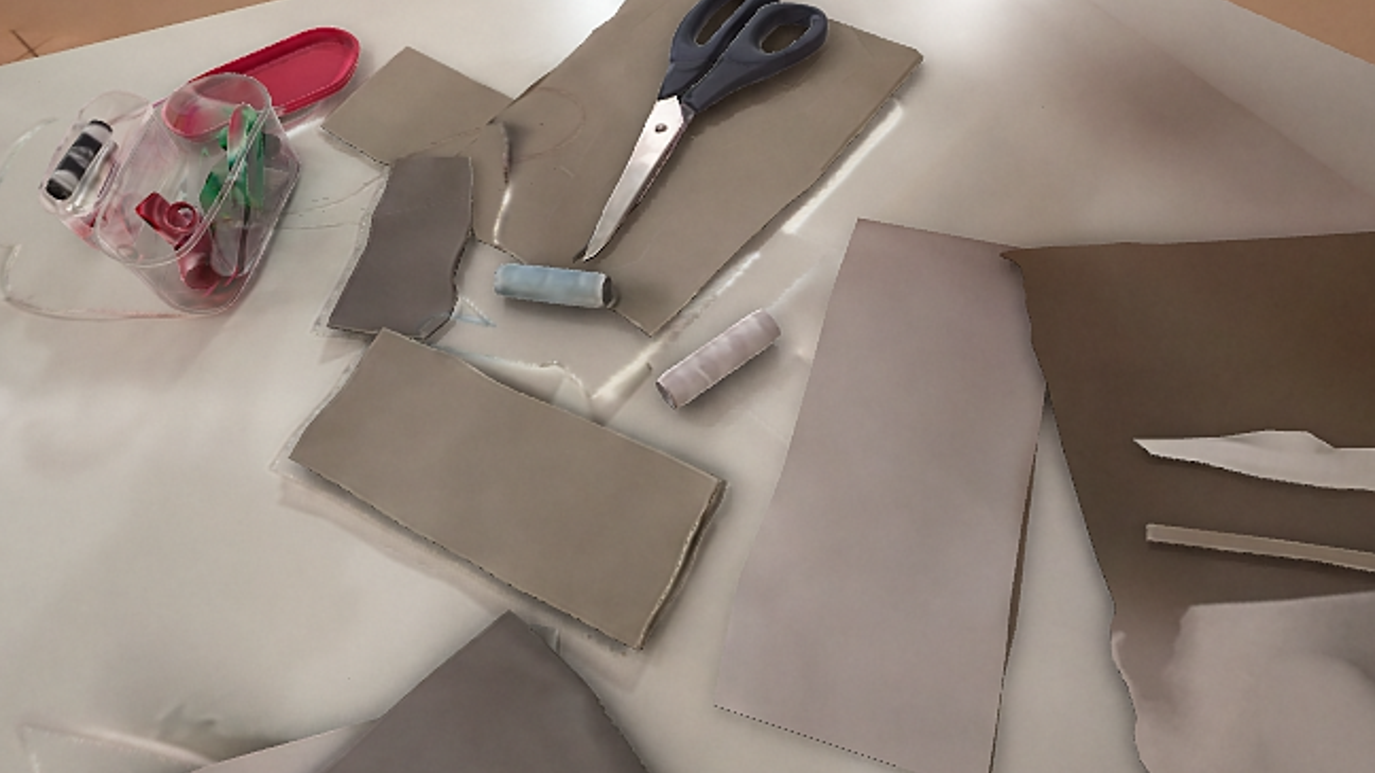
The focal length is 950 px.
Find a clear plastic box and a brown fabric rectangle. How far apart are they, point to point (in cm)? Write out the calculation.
Clear plastic box: pixel (183, 122), depth ≈ 50.8 cm
Brown fabric rectangle: pixel (612, 510), depth ≈ 36.5 cm
Difference across the image ≈ 28.5 cm
Depth difference = 50.8 − 36.5 = 14.3 cm
Total distance = √(difference across the image² + depth difference²) = √(28.5² + 14.3²) = 31.9 cm
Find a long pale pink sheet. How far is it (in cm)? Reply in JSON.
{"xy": [921, 453], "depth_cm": 35.8}
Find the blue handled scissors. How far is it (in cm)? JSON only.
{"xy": [728, 58], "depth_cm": 48.8}
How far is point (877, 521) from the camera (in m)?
0.346
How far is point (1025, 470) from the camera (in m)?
0.346
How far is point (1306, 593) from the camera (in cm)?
30.5
